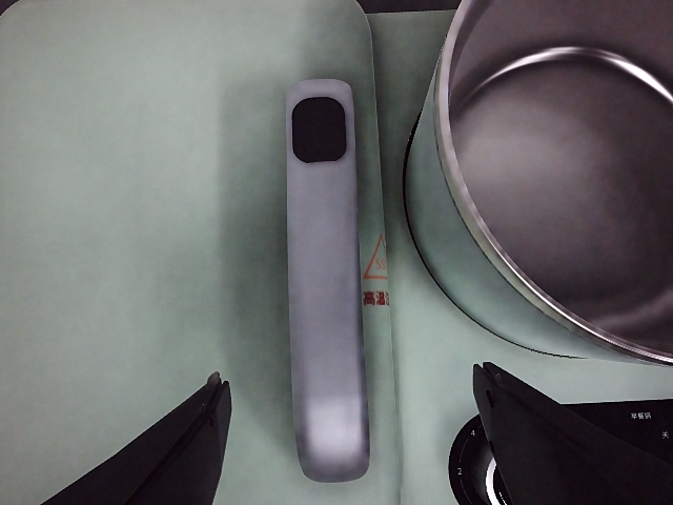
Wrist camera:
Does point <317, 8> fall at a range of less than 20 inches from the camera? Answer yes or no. yes
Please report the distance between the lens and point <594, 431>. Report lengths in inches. Looks like 3.6 inches.
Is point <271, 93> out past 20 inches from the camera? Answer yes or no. no
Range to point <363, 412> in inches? It's about 6.3 inches away.
